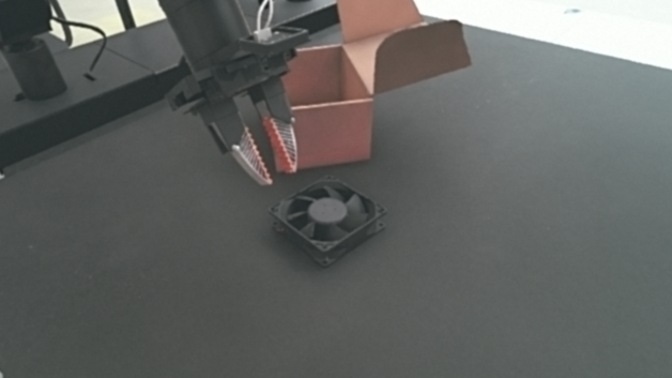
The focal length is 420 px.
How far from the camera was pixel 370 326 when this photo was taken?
0.367m

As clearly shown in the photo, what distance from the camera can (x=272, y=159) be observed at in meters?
0.581

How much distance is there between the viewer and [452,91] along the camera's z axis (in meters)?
0.725

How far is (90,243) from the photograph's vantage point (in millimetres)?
455

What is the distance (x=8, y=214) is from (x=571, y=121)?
2.481 feet

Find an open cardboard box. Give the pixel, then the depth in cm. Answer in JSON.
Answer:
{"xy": [382, 33], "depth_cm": 65.3}

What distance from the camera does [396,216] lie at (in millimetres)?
484

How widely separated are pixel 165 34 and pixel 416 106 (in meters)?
0.504

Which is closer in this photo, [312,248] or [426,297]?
[426,297]

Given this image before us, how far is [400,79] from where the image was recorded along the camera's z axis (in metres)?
0.519

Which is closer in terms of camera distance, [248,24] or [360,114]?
[360,114]

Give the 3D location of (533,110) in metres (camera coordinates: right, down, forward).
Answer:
(0.290, -0.108, 0.669)

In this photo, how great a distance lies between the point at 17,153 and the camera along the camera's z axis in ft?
1.937

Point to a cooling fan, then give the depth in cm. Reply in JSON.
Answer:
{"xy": [330, 223], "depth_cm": 44.0}

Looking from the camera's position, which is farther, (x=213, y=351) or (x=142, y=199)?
(x=142, y=199)

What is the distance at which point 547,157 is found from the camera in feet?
1.874

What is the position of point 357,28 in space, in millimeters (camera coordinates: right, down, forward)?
(27, -220, 646)

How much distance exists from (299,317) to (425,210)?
0.201 metres

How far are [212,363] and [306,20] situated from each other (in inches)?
30.19
